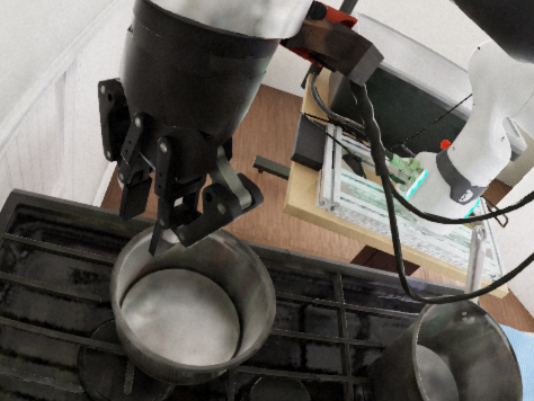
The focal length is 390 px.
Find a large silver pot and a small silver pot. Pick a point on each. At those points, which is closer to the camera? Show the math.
Large silver pot: pixel (451, 377), depth ≈ 48.0 cm
Small silver pot: pixel (190, 296), depth ≈ 43.1 cm
Compare the depths: 43.1 < 48.0
Answer: small silver pot
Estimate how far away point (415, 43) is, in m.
1.07
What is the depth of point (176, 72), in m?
0.16
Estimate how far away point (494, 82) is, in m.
0.55
